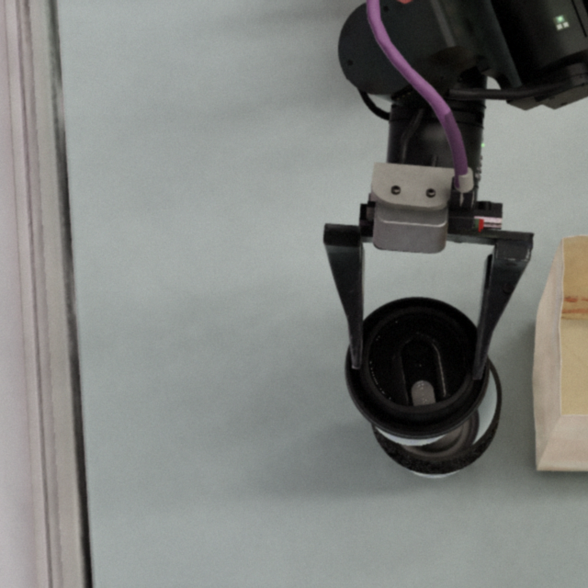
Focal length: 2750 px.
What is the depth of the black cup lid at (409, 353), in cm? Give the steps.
Actual size ≈ 9.1 cm
Opposite edges: (388, 302), (443, 434)
Size in pixels = √((443 - 388)² + (434 - 302)²) = 143 px
Distance = focal length · actual size / size in pixels = 2750 · 9.1 / 143 = 175.0 cm
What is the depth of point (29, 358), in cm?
201.9
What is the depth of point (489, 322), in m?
1.667
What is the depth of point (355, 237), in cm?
161.6
